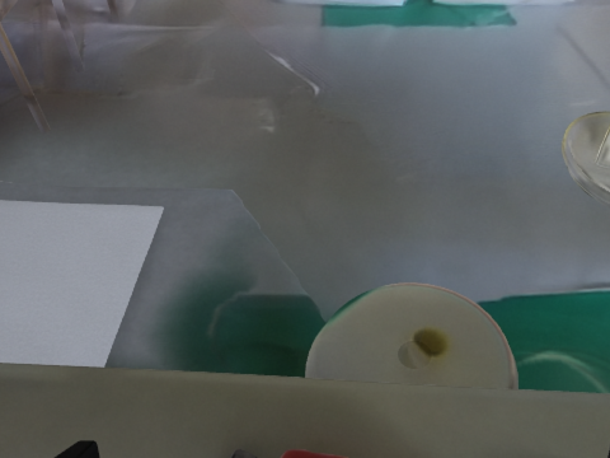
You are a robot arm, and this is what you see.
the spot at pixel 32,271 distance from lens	105.6 cm
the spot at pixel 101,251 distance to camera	108.5 cm
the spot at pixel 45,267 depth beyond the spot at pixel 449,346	49.7 cm
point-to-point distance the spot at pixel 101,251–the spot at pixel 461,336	71.9 cm
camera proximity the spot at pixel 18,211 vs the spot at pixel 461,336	the spot at pixel 461,336
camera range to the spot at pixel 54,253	108.4 cm
